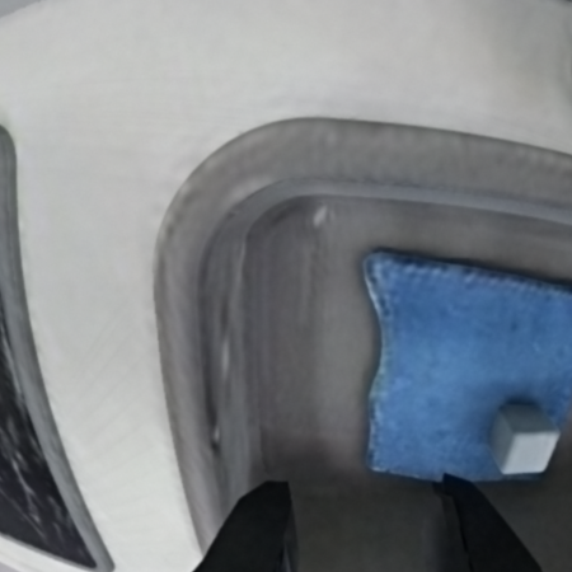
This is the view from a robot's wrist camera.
how far do I still have to push forward to be even with the cube
Answer:
2.1 in
how far do I still have to push forward to be even with the blue cloth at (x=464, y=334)
Answer:
3.0 in
how far do I still have to push forward to be even with pixel (x=150, y=545)
Answer:
0.7 in
how far do I still have to push forward to be even with pixel (x=552, y=197)
Answer:
0.6 in
If the end effector should aim straight at the blue cloth, what in-plane move is needed?
Answer:
right: 1.9 in, up: 0.7 in
